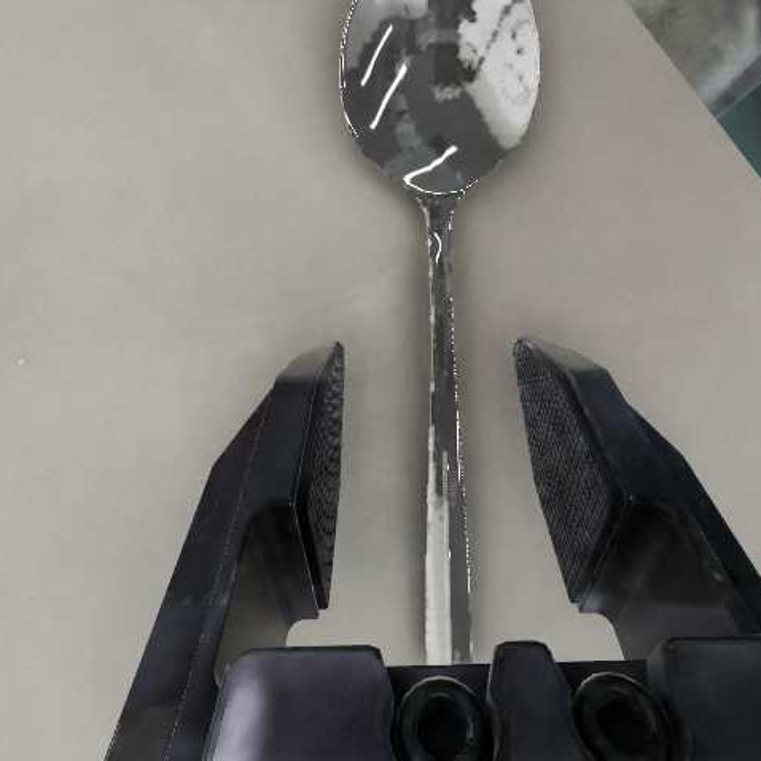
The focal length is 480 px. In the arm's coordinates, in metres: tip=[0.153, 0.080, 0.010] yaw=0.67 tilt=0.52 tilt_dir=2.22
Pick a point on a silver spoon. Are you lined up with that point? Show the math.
Silver spoon: at (454, 56)
Where the gripper would land: (434, 343)
Error right in the image ≈ 0.005 m
Error up in the image ≈ 0.064 m
Image right, in the arm's axes = (cos(yaw), sin(yaw)) = (cos(0.67), sin(0.67)) = (0.784, 0.621)
Image up, in the arm's axes = (-sin(yaw), cos(yaw)) = (-0.621, 0.784)
Move = error right × image right + error up × image up = 0.005 × (0.784, 0.621) + 0.064 × (-0.621, 0.784) = (-0.036, 0.053) m
Target = tip + move = (0.153, 0.080) + (-0.036, 0.053) = (0.117, 0.133) m
Distance to move = √((-0.036)² + 0.053²) = 0.064 m
Lined up (within 0.02 m)? 0.064 ≥ 0.02, so no
